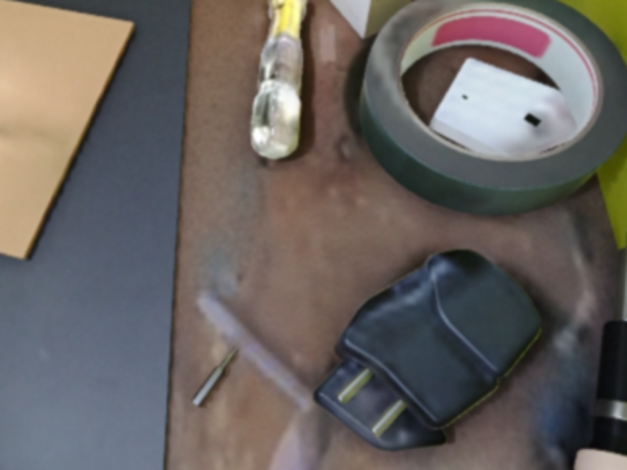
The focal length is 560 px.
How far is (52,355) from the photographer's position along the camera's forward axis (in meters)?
0.203

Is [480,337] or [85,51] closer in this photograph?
[480,337]

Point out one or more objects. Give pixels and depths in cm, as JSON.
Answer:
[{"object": "black charger", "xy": [452, 350], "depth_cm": 19.3}, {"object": "screwdriver", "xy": [276, 64], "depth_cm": 24.1}, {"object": "tape roll", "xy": [593, 96], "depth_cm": 23.9}]

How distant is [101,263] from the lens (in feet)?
0.716

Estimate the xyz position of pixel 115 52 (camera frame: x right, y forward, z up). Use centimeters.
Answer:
(-9.3, 25.5, 8.6)

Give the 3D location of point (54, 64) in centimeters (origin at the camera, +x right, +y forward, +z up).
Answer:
(-12.2, 25.1, 8.0)

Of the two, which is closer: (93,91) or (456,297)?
(456,297)

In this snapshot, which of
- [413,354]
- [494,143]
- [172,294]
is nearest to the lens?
[413,354]

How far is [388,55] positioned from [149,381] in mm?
162

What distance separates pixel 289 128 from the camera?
0.229 metres

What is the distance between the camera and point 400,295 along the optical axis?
199 millimetres

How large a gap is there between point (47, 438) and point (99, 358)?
3.1 centimetres

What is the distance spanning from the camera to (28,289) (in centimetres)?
21.2

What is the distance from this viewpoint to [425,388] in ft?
0.616

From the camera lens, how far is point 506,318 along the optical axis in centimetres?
19.5

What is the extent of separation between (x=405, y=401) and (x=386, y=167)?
9.7cm

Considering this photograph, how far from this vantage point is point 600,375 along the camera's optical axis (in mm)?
201

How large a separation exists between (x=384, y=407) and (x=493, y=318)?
0.153 feet
